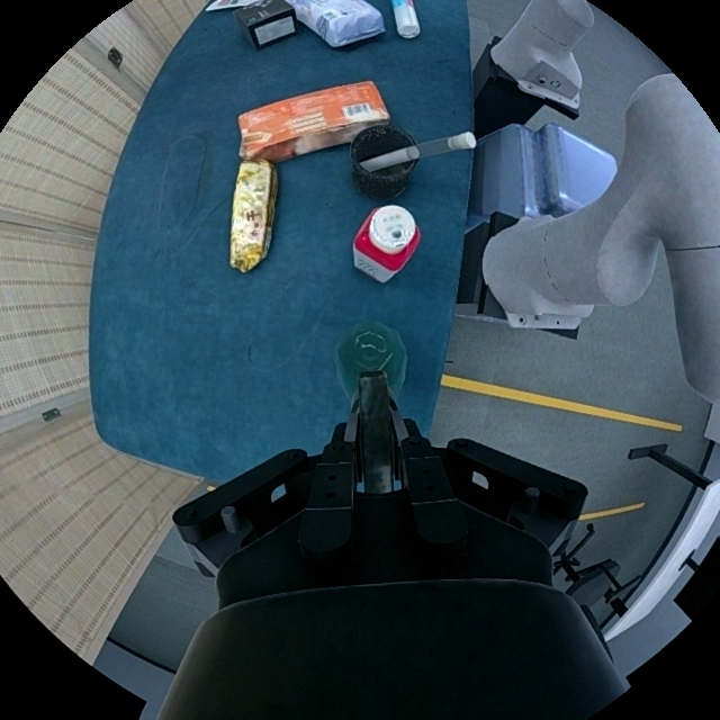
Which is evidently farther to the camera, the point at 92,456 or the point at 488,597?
the point at 92,456

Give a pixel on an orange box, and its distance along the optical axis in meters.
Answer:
(311,115), 0.325 meters

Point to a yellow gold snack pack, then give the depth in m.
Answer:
[248,249], 0.381 m

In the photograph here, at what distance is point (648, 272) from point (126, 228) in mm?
772

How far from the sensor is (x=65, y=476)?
1.257 feet

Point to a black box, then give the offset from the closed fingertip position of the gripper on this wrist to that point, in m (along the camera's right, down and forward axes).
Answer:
[267,41], offset (-0.194, -0.679, 0.159)

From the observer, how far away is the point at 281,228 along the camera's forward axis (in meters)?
0.407

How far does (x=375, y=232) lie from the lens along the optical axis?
0.772 ft

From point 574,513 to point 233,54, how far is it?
808 millimetres

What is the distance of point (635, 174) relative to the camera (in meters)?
0.111

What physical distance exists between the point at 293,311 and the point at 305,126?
0.287m

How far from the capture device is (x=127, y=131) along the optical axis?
1.344 feet

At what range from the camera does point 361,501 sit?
0.265 feet

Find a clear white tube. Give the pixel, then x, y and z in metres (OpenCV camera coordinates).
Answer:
[428, 146], at (0.080, -0.251, 0.276)

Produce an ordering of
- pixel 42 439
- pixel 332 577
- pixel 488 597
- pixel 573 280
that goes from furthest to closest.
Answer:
pixel 42 439, pixel 573 280, pixel 332 577, pixel 488 597

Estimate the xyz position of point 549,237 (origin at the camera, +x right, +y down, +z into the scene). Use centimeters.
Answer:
(20.8, -13.4, 25.6)

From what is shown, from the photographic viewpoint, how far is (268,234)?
1.283ft

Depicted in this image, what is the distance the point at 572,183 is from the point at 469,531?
59.1cm

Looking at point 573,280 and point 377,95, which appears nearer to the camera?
point 573,280

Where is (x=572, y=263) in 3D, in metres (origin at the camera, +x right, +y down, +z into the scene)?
(0.210, -0.095, 0.226)

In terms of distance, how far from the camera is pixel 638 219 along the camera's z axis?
0.425ft
